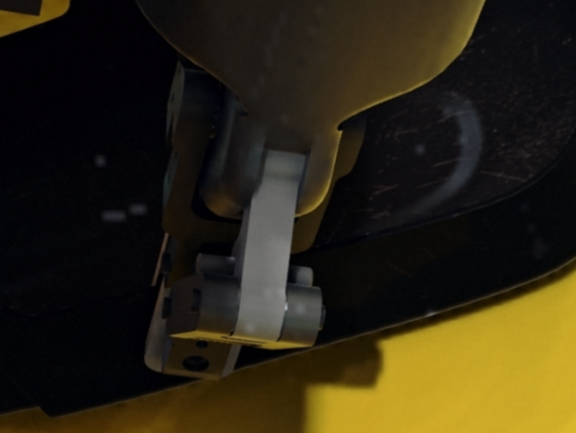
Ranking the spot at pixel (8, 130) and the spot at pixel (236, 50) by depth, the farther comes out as the spot at pixel (8, 130).
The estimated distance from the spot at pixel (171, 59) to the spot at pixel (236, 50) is 9.1 in.
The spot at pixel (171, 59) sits 25.1 in from the camera.
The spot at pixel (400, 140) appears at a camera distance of 22.9 in.
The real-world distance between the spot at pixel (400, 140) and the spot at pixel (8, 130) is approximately 5.3 in.
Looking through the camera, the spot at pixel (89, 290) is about 23.5 in away.
